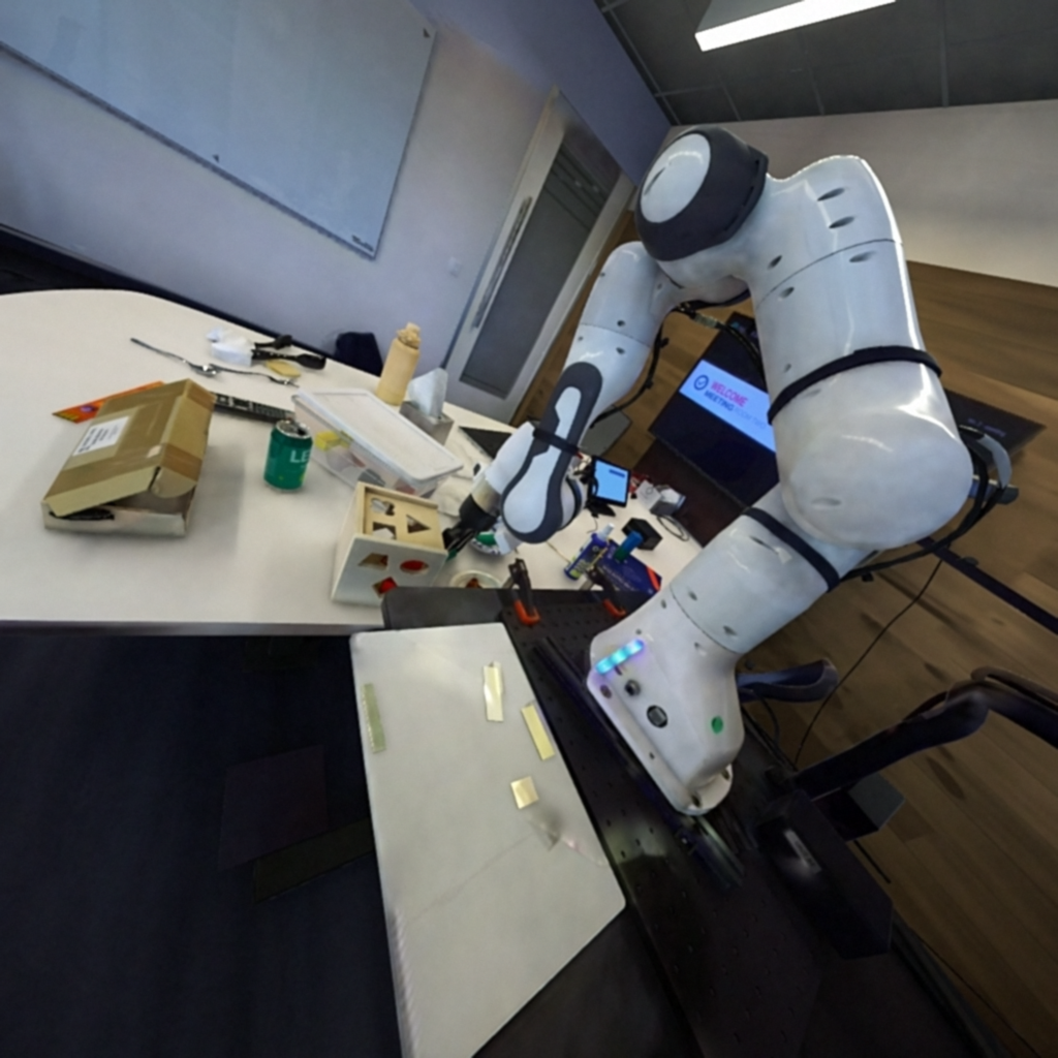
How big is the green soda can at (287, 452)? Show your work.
Physical span ≈ 12.9 cm
Edges: (281, 489), (294, 421)
Span in pixels = √((294 − 281)² + (489 − 421)²) = 69 px
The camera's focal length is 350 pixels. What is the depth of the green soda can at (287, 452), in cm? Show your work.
Distance = focal length × physical span ÷ span in pixels = 350 × 12.9 ÷ 69 = 65.4 cm
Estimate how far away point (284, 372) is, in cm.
99.9
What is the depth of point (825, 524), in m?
0.26
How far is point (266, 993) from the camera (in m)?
0.70
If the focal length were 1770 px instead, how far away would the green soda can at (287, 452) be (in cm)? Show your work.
Distance = focal length × physical span ÷ span in pixels = 1770 × 12.9 ÷ 69 = 330.9 cm
